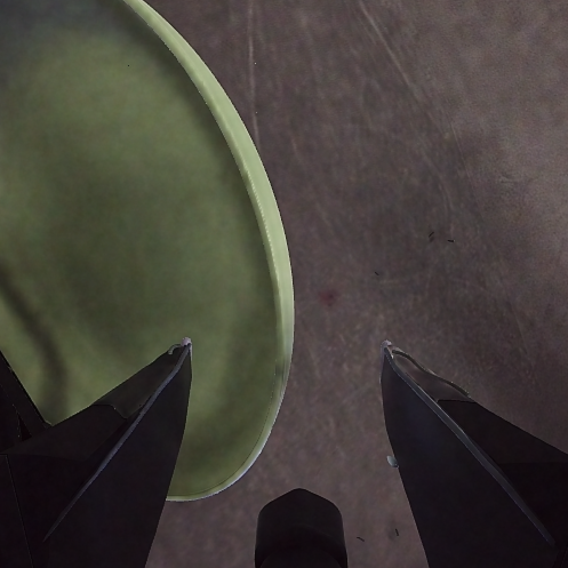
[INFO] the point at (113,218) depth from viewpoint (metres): 0.194
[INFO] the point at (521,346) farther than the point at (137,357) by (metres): 0.107
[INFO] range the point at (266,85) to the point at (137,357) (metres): 0.216
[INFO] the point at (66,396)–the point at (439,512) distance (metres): 0.199
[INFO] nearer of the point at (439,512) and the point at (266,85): point at (439,512)
